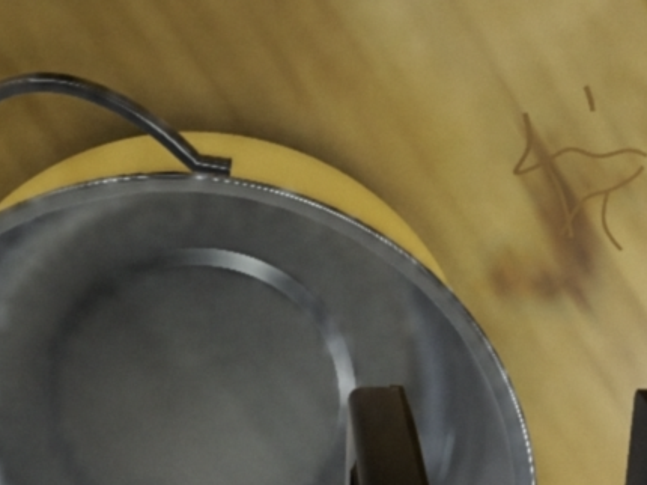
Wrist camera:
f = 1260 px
From the lens, the point at (241,252) is about 25.5 cm away.
The segment joining the point at (241,252) and the point at (432,42) has a length of 5.6 cm.
From where the picture was taken, the point at (432,42) is about 24.5 cm away.
The depth of the point at (35,198) is 19.4 cm.
The point at (91,386) is at a depth of 26.1 cm.
